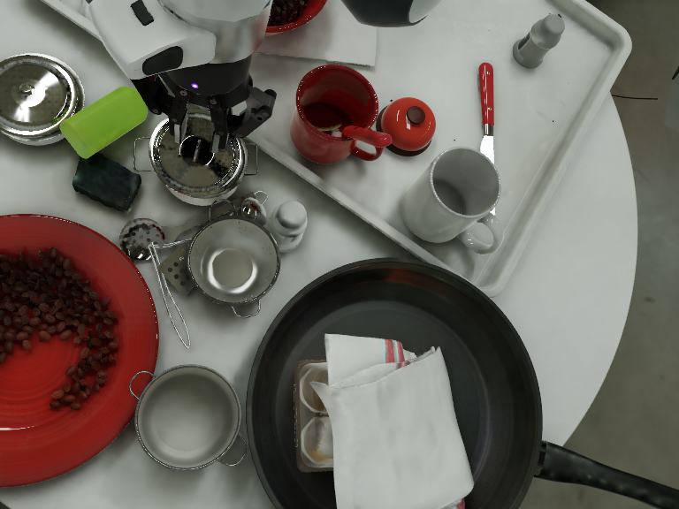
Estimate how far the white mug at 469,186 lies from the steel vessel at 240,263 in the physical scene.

0.276m

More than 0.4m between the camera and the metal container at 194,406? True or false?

true

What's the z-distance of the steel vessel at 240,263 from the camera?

0.726m

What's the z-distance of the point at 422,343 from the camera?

0.753m

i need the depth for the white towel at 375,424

0.615m

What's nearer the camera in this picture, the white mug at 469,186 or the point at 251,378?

the point at 251,378

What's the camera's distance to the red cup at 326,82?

0.754m

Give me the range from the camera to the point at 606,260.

0.843m

